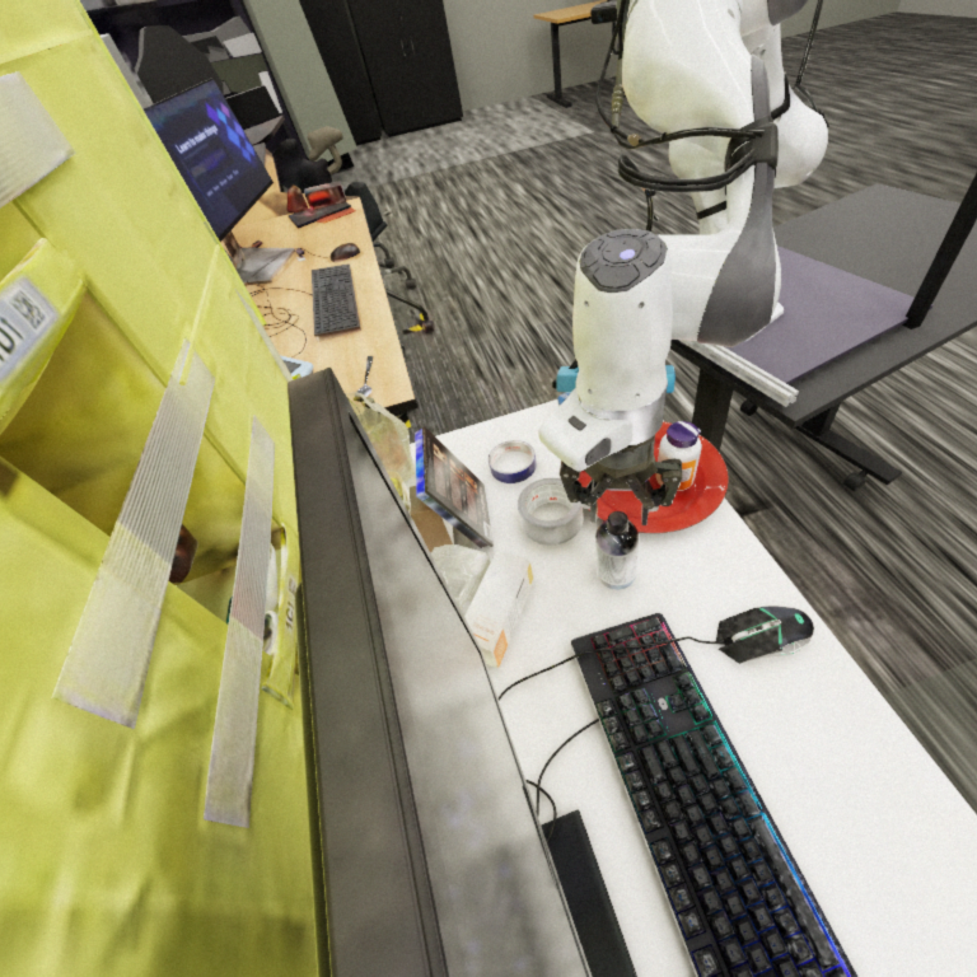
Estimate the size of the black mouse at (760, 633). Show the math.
Actual size ≈ 11.8 cm
Edge pixels: (718, 641), (812, 624)
Size in pixels = sqrt((812 - 718)^2 + (641 - 624)^2) = 96 px
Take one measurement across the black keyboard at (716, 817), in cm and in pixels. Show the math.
Actual size ≈ 13.4 cm
Edge pixels: (649, 853), (759, 794)
Size in pixels = sqrt((759 - 649)^2 + (853 - 794)^2) = 125 px
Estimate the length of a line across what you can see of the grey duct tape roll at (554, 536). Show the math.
Actual size ≈ 11.2 cm
Edge pixels: (550, 478), (550, 545)
Size in pixels = 545 - 478 = 67 px
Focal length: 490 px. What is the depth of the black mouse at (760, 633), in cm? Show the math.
Depth = focal length * actual size / size in pixels = 490 * 11.8 / 96 = 60.2 cm
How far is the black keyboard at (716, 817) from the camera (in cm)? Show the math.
Depth = focal length * actual size / size in pixels = 490 * 13.4 / 125 = 52.5 cm
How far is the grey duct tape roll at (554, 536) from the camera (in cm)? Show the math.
Depth = focal length * actual size / size in pixels = 490 * 11.2 / 67 = 81.9 cm
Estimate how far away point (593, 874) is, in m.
0.51
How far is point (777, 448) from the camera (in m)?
1.83
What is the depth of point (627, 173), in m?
0.41
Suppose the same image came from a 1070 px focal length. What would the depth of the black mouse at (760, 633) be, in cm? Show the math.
Depth = focal length * actual size / size in pixels = 1070 * 11.8 / 96 = 131.5 cm
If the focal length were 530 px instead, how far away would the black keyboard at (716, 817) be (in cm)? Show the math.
Depth = focal length * actual size / size in pixels = 530 * 13.4 / 125 = 56.8 cm
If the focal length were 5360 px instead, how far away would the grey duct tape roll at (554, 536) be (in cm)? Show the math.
Depth = focal length * actual size / size in pixels = 5360 * 11.2 / 67 = 896.0 cm
